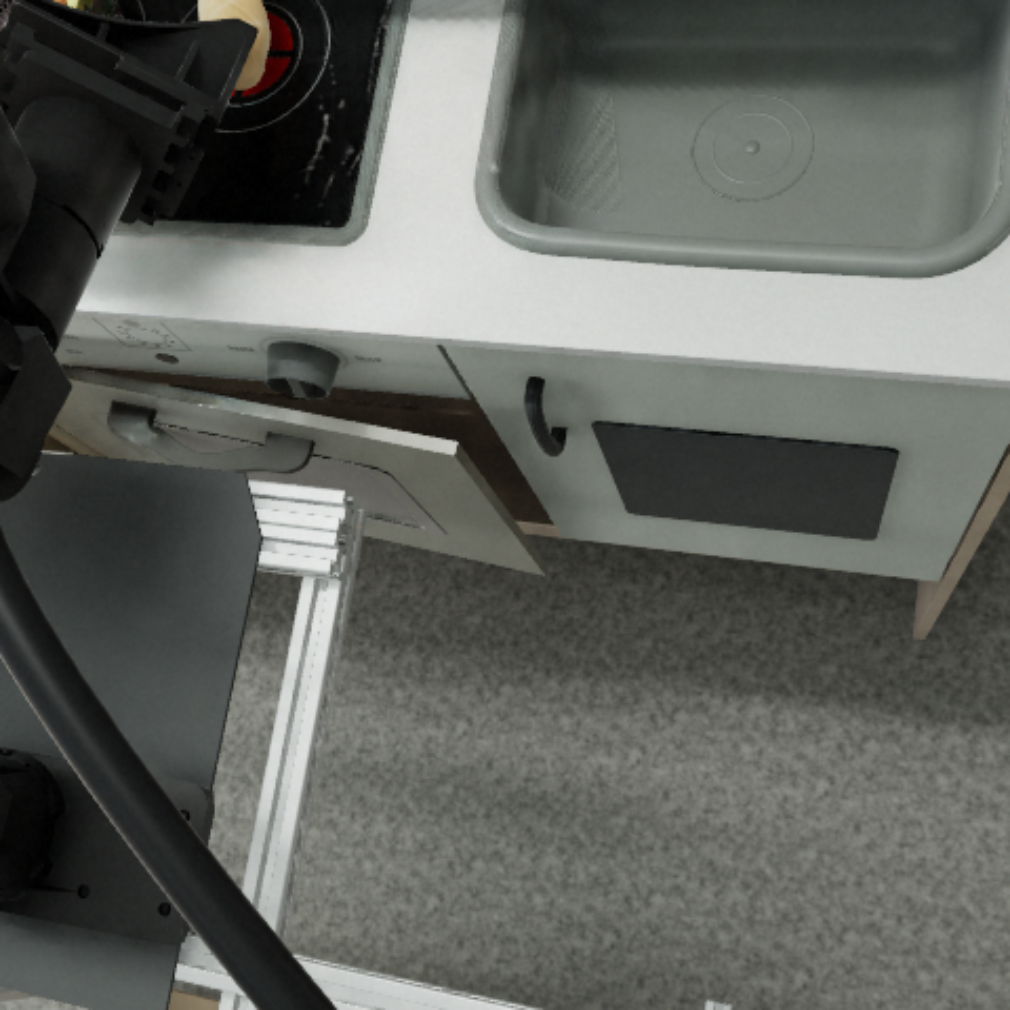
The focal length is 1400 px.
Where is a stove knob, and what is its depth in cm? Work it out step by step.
Location: (316, 373)
Endpoints: (265, 364), (336, 376)
Apparent size = sqrt((336 - 265)^2 + (376 - 364)^2) = 72 px
Physical size ≈ 3.8 cm
Distance = focal length * physical size / apparent size = 1400 * 3.8 / 72 = 73.9 cm
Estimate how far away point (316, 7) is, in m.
0.73
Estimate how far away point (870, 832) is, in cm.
118.3
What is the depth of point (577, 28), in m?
0.74
